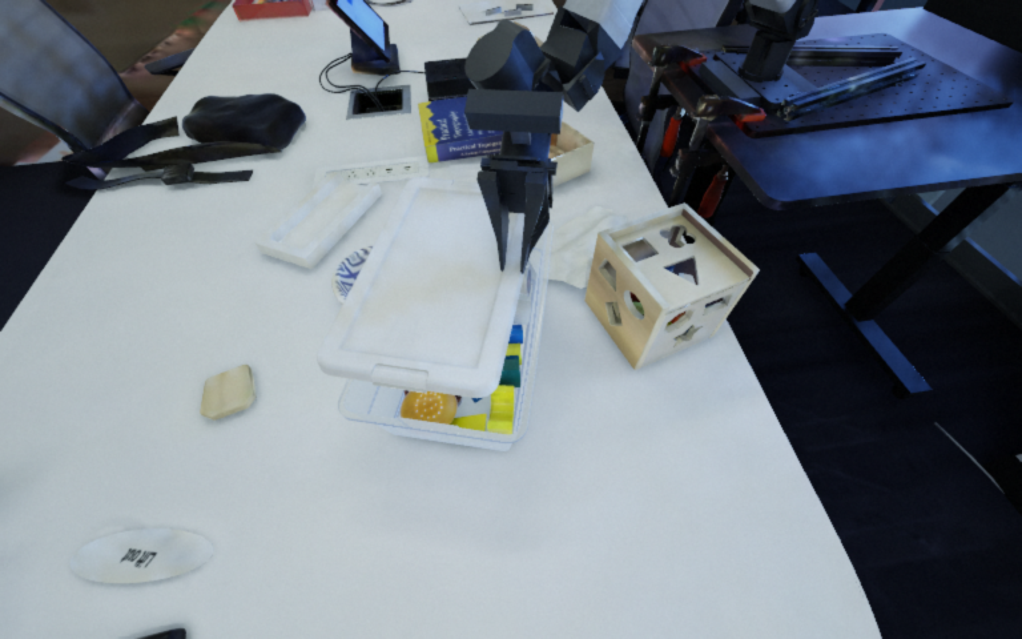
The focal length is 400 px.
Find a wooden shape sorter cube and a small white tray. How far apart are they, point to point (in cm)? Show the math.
Wooden shape sorter cube: pixel (712, 297), depth ≈ 47.8 cm
Small white tray: pixel (294, 245), depth ≈ 71.2 cm
Difference across the image ≈ 63.6 cm
Depth difference = 71.2 - 47.8 = 23.4 cm
Total distance = √(difference across the image² + depth difference²) = √(63.6² + 23.4²) = 67.8 cm
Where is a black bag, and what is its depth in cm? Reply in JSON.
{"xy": [244, 119], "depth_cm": 90.1}
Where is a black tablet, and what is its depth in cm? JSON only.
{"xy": [370, 52], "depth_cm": 111.5}
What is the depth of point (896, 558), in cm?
105.6
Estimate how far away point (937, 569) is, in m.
1.041
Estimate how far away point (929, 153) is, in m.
0.588
